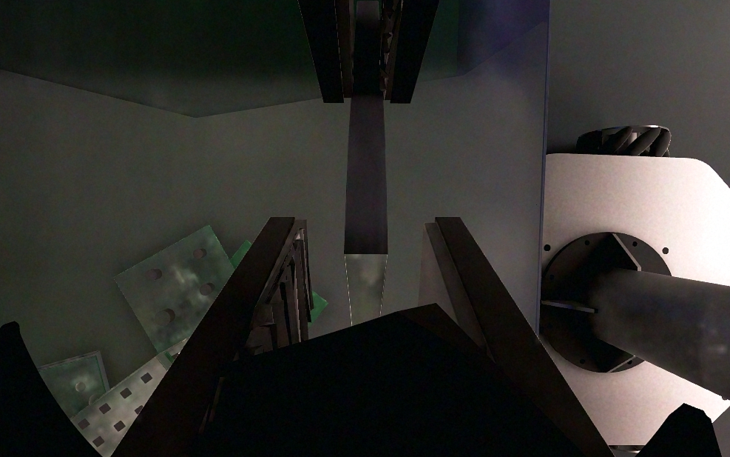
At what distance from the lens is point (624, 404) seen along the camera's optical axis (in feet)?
2.205

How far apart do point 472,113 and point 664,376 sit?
74.5 cm

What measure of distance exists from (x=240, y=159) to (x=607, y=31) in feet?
3.730

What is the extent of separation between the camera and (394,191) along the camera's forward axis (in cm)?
21.4

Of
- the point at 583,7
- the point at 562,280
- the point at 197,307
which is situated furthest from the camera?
the point at 583,7

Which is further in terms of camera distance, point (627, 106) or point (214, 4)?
point (627, 106)

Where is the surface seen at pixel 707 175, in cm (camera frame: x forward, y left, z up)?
(67.1, -61.7, 9.5)

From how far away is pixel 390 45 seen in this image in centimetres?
9.3

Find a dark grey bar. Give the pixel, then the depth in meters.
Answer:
[372,223], 0.103 meters

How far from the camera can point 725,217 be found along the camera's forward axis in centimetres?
67.4

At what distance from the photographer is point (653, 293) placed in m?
0.504

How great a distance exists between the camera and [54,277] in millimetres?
206

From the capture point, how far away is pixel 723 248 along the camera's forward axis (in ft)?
2.214

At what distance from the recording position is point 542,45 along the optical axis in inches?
8.52

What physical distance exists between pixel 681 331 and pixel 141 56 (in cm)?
59.3

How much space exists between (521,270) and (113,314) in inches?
9.17

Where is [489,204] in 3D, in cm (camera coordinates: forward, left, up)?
(21.6, -7.2, 1.4)

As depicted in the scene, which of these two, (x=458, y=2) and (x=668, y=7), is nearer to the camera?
(x=458, y=2)
